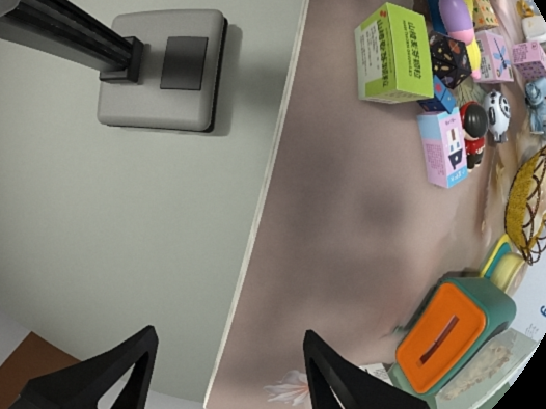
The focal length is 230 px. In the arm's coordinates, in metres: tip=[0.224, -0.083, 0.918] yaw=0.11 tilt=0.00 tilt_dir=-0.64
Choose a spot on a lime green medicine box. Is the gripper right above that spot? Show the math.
Lime green medicine box: pixel (406, 66)
Going straight down, the gripper lands at: (243, 156)
Error right in the picture ≈ 0.136 m
Error up in the picture ≈ 0.162 m
Picture right, in the arm's axes = (cos(yaw), sin(yaw)) = (cos(0.11), sin(0.11)) = (0.994, 0.110)
Picture up, in the arm's axes = (-sin(yaw), cos(yaw)) = (-0.110, 0.994)
Move = error right × picture right + error up × picture up = 0.136 × (0.994, 0.110) + 0.162 × (-0.110, 0.994) = (0.117, 0.176) m
Target = tip + move = (0.224, -0.083) + (0.117, 0.176) = (0.341, 0.093) m
Distance to move = √(0.117² + 0.176²) = 0.211 m
Lined up (within 0.02 m)? 0.211 ≥ 0.02, so no
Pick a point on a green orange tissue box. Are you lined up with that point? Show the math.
Green orange tissue box: pixel (454, 333)
Going straight down, the gripper lands at: (243, 156)
Error right in the picture ≈ 0.304 m
Error up in the picture ≈ -0.148 m
Picture right, in the arm's axes = (cos(yaw), sin(yaw)) = (cos(0.11), sin(0.11)) = (0.994, 0.110)
Picture up, in the arm's axes = (-sin(yaw), cos(yaw)) = (-0.110, 0.994)
Move = error right × picture right + error up × picture up = 0.304 × (0.994, 0.110) + (-0.148) × (-0.110, 0.994) = (0.318, -0.114) m
Target = tip + move = (0.224, -0.083) + (0.318, -0.114) = (0.542, -0.197) m
Distance to move = √(0.318² + (-0.114)²) = 0.338 m
Lined up (within 0.02 m)? 0.338 ≥ 0.02, so no
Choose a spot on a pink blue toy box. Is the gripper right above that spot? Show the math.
Pink blue toy box: pixel (449, 167)
Going straight down, the gripper lands at: (243, 156)
Error right in the picture ≈ 0.234 m
Error up in the picture ≈ 0.078 m, ignoring height (the point only appears below the landing spot because of the viewpoint)
Picture right, in the arm's axes = (cos(yaw), sin(yaw)) = (cos(0.11), sin(0.11)) = (0.994, 0.110)
Picture up, in the arm's axes = (-sin(yaw), cos(yaw)) = (-0.110, 0.994)
Move = error right × picture right + error up × picture up = 0.234 × (0.994, 0.110) + 0.078 × (-0.110, 0.994) = (0.224, 0.103) m
Target = tip + move = (0.224, -0.083) + (0.224, 0.103) = (0.448, 0.020) m
Distance to move = √(0.224² + 0.103²) = 0.247 m
Lined up (within 0.02 m)? 0.247 ≥ 0.02, so no
